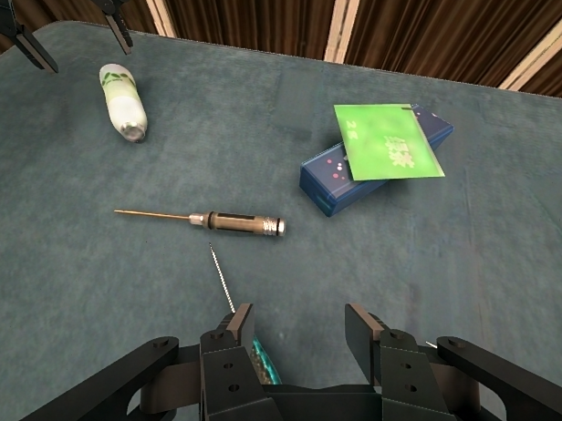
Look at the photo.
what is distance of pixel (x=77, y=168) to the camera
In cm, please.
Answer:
roughly 26.9 cm
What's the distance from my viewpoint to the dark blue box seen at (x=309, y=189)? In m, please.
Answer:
roughly 0.236 m
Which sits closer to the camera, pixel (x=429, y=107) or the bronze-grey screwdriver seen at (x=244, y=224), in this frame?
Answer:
the bronze-grey screwdriver seen at (x=244, y=224)
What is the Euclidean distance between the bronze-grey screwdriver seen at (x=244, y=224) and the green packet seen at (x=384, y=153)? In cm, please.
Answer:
roughly 14.9 cm
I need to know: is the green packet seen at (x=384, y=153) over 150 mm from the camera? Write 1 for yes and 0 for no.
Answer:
1
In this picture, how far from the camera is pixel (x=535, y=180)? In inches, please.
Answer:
roughly 10.1 in
